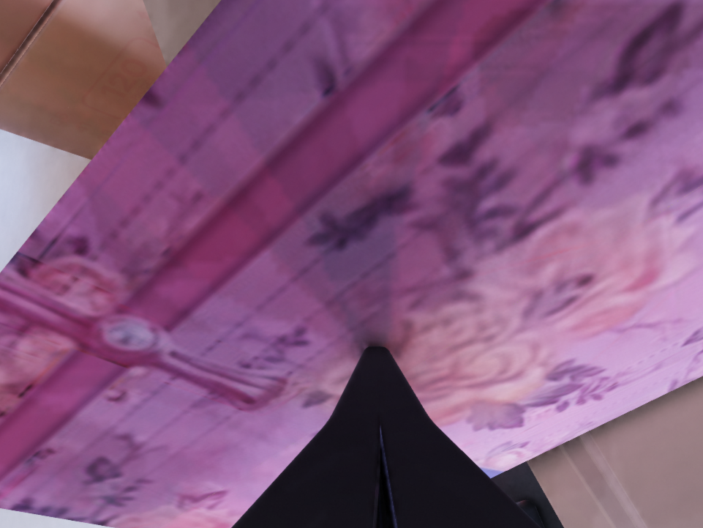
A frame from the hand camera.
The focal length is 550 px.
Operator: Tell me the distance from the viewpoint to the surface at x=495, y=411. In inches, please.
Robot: 5.8 in
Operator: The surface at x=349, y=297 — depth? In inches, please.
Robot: 4.1 in
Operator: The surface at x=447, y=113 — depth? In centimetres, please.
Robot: 7.9 cm
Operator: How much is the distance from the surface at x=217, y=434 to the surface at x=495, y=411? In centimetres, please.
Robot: 7.3 cm
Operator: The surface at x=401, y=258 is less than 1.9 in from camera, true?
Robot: nope
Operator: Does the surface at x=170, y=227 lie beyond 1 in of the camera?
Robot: yep
